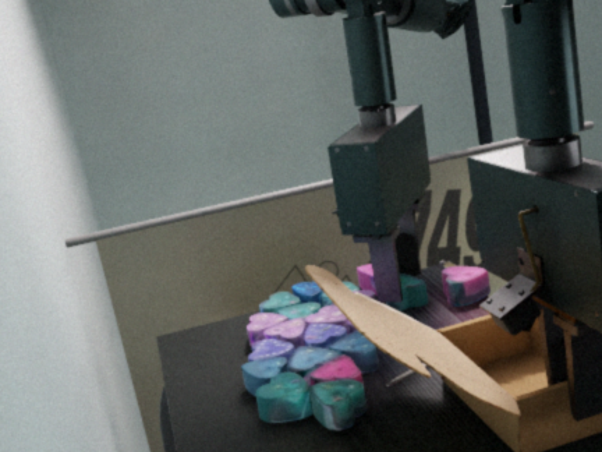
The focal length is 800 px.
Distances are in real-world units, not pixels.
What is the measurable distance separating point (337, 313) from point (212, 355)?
4.98 inches

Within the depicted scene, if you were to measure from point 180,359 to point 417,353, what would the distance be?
329mm

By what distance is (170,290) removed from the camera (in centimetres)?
93.2

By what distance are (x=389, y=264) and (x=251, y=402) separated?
0.613ft

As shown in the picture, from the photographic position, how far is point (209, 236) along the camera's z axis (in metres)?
0.925

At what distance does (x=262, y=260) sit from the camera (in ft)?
3.111

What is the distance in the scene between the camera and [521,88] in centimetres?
47.0

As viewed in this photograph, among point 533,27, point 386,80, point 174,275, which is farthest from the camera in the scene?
point 174,275

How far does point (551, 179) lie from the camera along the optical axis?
1.511 feet

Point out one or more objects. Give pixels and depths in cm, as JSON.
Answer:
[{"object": "pink heart candle", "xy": [466, 290], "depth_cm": 77.1}, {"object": "blue heart candle", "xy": [254, 381], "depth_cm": 66.8}, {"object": "teal heart candle", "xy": [330, 408], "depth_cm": 60.1}]

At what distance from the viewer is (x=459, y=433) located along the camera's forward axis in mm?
577

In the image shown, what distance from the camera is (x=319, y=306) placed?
79.1 centimetres

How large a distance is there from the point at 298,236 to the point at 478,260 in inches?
9.42

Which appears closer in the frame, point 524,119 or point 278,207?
point 524,119

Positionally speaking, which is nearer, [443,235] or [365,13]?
[365,13]

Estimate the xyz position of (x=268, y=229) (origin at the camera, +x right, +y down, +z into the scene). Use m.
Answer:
(-0.038, 0.004, 0.940)

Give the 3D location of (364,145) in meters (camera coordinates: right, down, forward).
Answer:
(0.054, -0.068, 0.681)

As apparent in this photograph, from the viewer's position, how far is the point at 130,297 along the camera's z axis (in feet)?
3.027
